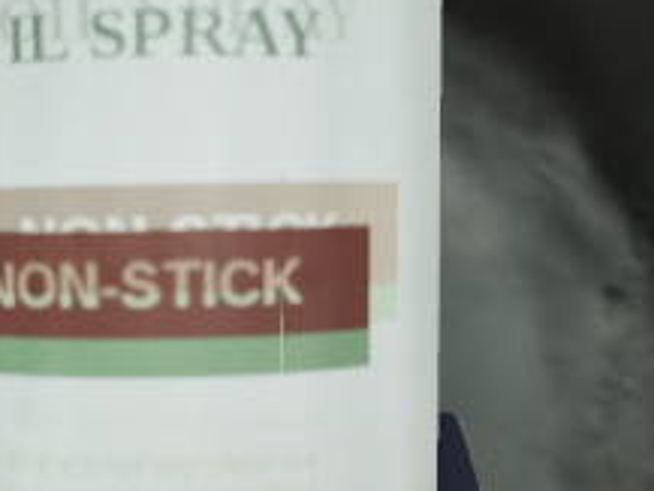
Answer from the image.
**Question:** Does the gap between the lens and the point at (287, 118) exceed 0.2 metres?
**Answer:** no

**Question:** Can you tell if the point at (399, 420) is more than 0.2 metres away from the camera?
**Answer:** no

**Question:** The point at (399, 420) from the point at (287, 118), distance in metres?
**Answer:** about 0.029 metres

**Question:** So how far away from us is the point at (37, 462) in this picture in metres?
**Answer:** about 0.110 metres

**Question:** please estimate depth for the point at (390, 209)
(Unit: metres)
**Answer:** about 0.119 metres

